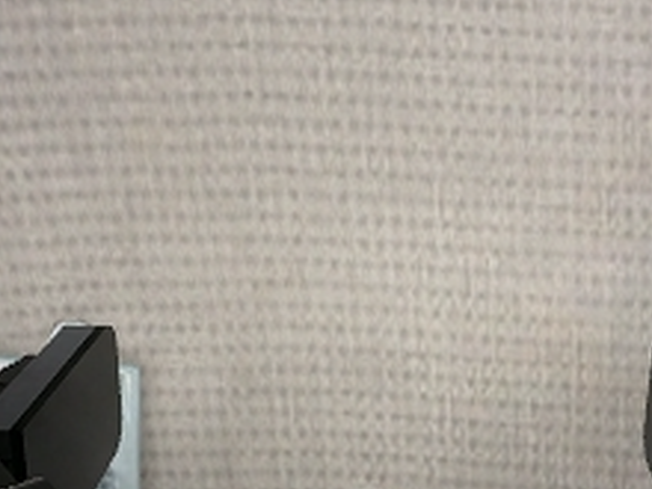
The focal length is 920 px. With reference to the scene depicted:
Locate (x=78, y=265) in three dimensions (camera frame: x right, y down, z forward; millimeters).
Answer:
(-120, 10, 462)

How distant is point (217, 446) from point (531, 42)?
25.5cm

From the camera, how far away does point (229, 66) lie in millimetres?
426

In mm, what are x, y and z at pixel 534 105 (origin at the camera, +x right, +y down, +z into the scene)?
(95, -63, 415)

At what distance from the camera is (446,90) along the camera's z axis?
1.372 ft

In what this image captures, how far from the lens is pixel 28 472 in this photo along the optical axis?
0.115m

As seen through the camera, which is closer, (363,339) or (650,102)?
(650,102)

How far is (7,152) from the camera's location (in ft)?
1.476

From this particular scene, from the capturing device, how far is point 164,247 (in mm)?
454

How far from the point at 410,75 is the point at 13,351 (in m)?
0.243

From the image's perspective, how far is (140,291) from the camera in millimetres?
462

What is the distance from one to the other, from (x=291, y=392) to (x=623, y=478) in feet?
0.574

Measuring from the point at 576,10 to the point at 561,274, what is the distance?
0.122 meters

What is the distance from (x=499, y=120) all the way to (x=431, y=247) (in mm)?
68

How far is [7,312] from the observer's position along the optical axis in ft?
1.553

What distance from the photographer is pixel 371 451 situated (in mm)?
473

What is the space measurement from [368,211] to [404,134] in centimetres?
4.0

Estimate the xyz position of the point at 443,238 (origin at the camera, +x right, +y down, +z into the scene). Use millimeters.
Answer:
(56, -3, 437)

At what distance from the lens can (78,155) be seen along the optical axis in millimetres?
446
